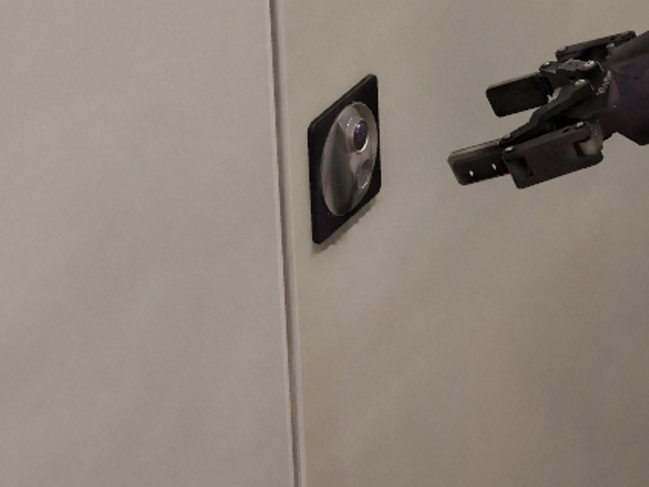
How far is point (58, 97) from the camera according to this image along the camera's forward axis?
7.293 feet

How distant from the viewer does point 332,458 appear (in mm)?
2625

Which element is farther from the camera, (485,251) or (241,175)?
(485,251)

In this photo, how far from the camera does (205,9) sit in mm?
2349

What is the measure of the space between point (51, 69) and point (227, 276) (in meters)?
0.276

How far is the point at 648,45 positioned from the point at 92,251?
1.242 feet

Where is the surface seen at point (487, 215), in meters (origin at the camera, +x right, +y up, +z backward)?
(0.114, 0.020, -2.762)

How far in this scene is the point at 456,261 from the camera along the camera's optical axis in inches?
107.61

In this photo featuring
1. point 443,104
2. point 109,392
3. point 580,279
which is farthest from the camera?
point 580,279

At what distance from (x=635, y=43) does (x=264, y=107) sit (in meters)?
0.232

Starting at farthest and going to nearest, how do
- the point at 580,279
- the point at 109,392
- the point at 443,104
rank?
the point at 580,279
the point at 443,104
the point at 109,392

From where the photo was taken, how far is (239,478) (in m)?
2.511

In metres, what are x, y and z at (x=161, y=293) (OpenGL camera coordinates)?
(-0.098, -0.030, -2.373)

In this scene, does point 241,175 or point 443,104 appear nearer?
point 241,175

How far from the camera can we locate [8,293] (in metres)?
2.219

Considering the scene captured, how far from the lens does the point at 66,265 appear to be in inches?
89.31

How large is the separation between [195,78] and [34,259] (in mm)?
182

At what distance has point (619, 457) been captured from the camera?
10.036 feet

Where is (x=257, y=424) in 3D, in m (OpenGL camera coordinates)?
(-0.042, -0.115, -2.518)

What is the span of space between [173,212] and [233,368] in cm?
14.8

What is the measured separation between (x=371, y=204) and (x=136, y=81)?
0.341m

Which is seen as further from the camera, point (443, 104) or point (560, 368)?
point (560, 368)

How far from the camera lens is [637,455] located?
3091 millimetres
